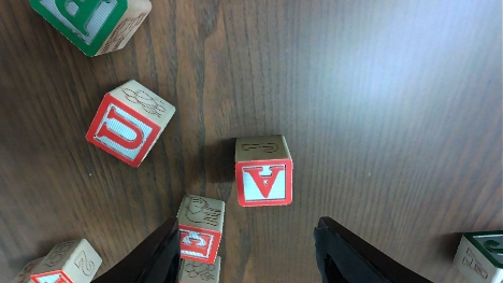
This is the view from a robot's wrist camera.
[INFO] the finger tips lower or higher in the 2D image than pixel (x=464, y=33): lower
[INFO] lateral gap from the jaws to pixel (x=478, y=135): right 139 mm
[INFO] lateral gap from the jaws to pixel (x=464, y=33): right 109 mm
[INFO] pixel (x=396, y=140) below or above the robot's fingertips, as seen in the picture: above
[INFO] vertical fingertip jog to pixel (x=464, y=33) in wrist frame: up 65 mm
